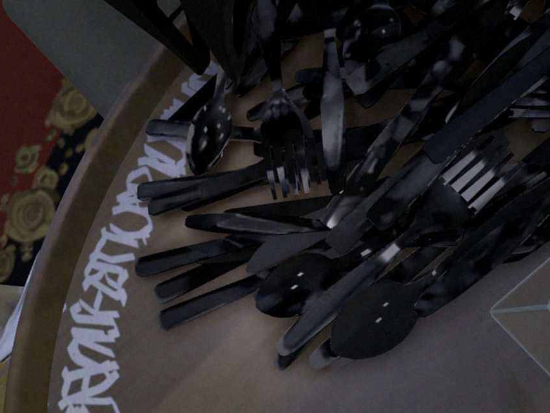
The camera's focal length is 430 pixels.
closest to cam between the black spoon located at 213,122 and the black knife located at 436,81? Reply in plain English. The black knife, I think.
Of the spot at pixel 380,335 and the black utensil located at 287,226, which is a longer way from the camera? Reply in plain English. The black utensil located at 287,226, it's more distant.
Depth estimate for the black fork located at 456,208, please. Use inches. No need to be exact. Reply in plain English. The black fork located at 456,208 sits about 9 in away.
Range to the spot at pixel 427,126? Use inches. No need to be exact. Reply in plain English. Somewhere near 10 in.
